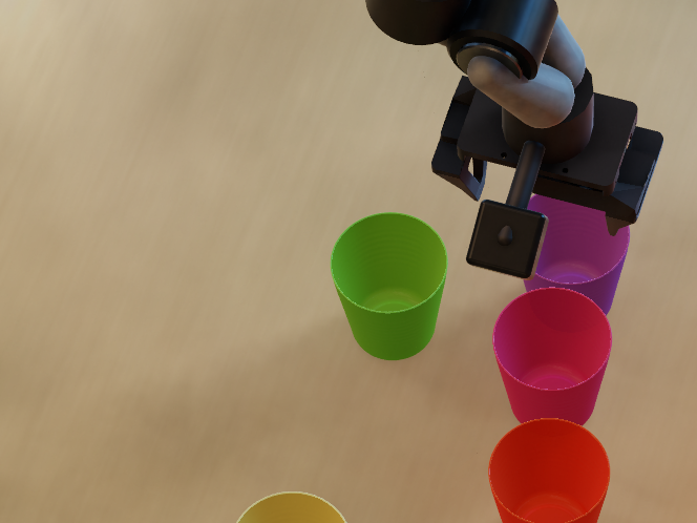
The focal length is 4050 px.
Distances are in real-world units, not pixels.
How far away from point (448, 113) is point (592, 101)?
11.3 centimetres

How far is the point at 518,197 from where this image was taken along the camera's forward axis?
2505mm

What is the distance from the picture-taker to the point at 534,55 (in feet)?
8.037

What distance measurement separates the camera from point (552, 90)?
2.480 meters

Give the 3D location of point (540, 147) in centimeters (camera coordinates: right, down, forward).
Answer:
(11.9, -7.1, 251.6)

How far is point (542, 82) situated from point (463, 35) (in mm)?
62

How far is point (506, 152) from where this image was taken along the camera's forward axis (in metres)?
2.543

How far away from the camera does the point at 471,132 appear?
2552 mm

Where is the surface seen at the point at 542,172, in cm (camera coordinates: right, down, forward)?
(12.1, -5.5, 253.8)

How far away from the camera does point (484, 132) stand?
8.371 feet

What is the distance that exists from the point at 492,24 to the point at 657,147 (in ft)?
0.612

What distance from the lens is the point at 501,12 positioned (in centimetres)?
244.6

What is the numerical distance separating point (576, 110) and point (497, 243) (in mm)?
95

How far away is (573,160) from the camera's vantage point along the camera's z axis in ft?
8.329
